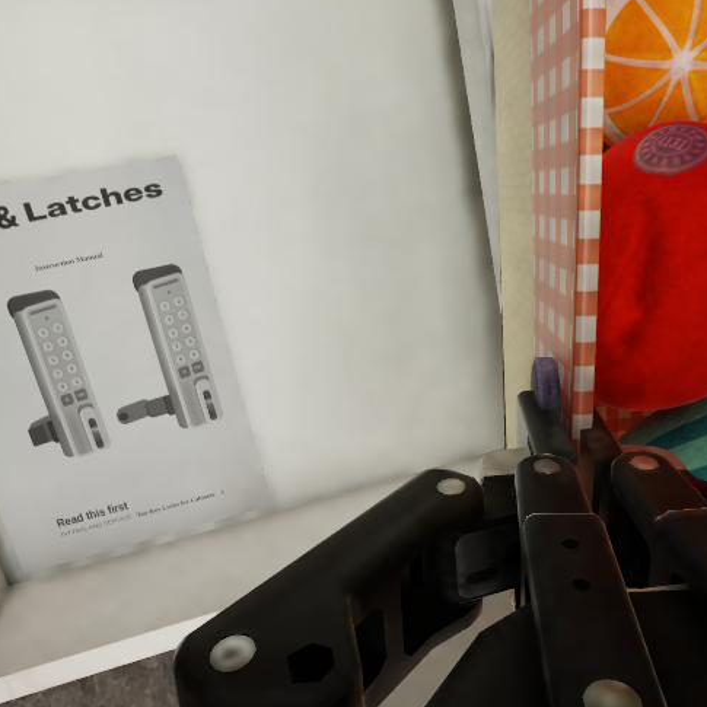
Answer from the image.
Q1. Left or right: which way must the jaws travel to line up with the instruction manual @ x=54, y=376? Tell me briefly.
A1. For the instruction manual, it's left.

Q2. Would the gripper still be short of the instruction manual after advancing 100 mm in the direction it points?
A2. Yes.

